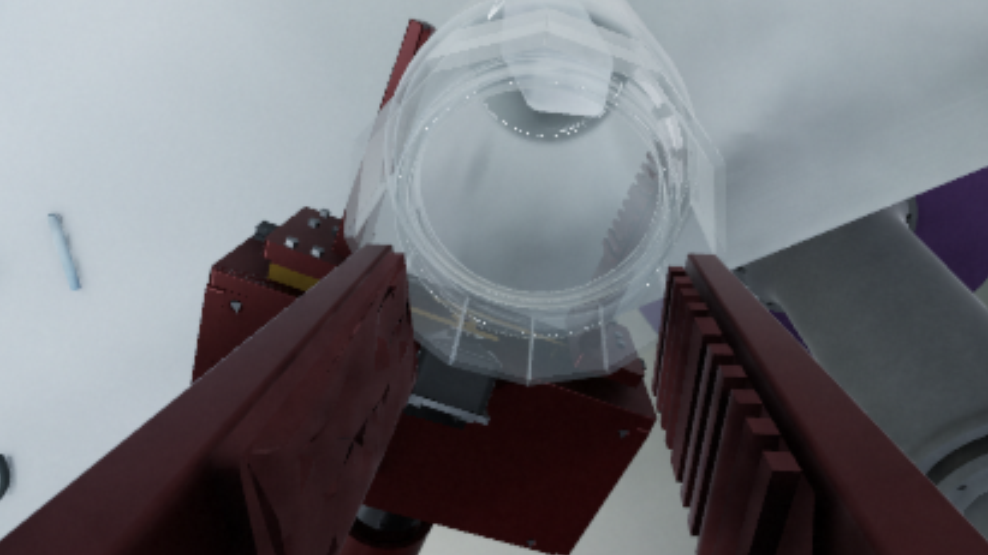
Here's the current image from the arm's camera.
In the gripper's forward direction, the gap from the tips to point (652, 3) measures 19.3 centimetres.
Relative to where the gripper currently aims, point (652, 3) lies 4.1 centimetres right and 5.5 centimetres up.
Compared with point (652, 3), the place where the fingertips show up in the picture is lower.
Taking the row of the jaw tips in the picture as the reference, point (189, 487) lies below it.
